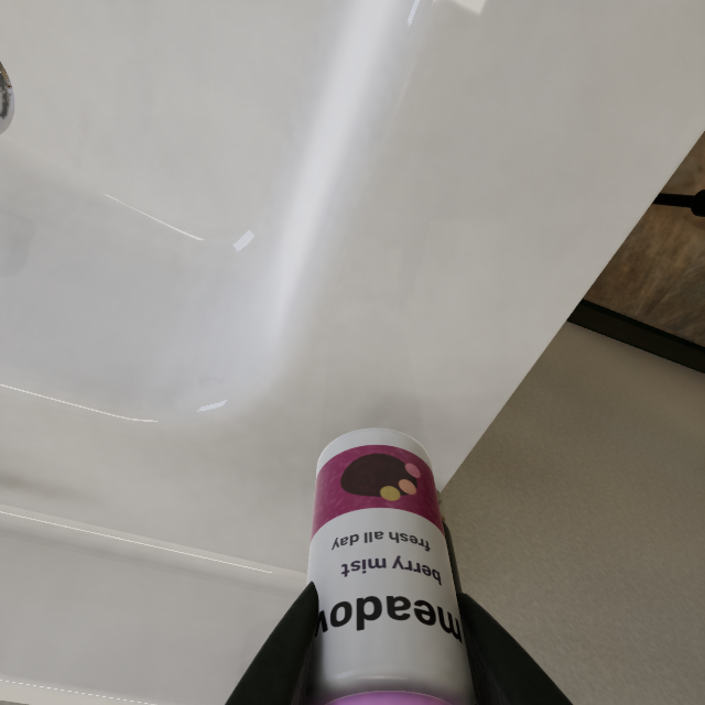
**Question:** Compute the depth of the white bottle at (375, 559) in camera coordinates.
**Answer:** approximately 0.111 m

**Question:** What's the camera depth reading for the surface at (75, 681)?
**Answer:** approximately 0.195 m

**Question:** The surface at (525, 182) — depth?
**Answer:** approximately 0.148 m

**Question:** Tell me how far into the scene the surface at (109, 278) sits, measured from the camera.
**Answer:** approximately 0.259 m

